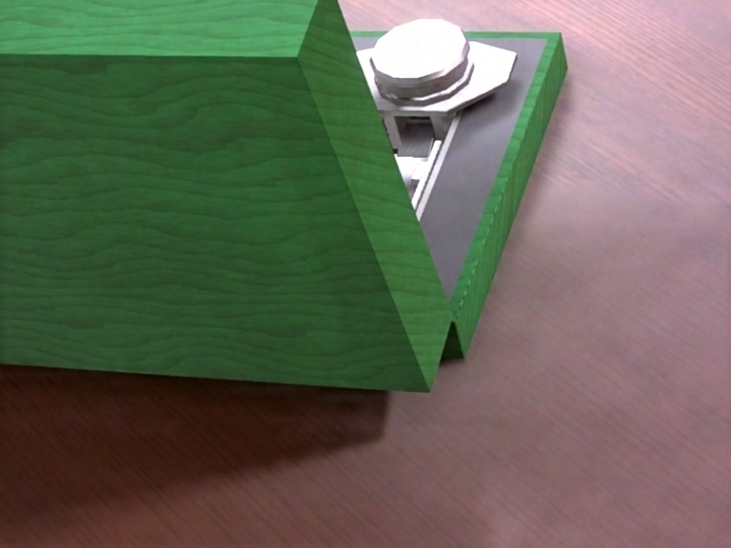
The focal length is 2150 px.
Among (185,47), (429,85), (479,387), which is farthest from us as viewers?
(429,85)

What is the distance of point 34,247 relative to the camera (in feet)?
1.949

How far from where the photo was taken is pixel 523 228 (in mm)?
667

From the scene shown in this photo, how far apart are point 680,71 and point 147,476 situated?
0.225 m

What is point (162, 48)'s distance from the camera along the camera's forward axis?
1.687 ft

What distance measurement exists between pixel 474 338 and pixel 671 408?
68mm

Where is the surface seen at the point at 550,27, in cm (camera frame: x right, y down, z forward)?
(6.4, -8.5, 74.0)

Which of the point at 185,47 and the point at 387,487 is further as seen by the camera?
the point at 387,487

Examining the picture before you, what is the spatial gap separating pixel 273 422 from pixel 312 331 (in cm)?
4.7

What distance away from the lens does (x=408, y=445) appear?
61.0 cm

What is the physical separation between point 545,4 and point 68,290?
0.228 metres

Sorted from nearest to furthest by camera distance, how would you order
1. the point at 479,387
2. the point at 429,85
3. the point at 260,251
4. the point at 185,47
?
the point at 185,47
the point at 260,251
the point at 479,387
the point at 429,85

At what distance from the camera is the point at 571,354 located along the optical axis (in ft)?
2.041

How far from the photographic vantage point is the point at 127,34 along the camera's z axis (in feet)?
1.709

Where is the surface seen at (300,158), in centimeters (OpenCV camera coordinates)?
(-1.6, -2.9, 53.1)

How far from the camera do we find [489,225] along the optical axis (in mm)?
646

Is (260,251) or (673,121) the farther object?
(673,121)

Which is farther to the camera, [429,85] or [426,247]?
[429,85]

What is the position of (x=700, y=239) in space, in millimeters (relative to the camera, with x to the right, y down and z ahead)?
(101, -10, 646)

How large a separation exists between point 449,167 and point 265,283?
0.367 feet

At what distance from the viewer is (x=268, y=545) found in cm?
59.4

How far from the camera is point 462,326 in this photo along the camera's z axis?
0.625m

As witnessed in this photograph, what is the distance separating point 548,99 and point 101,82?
213 mm
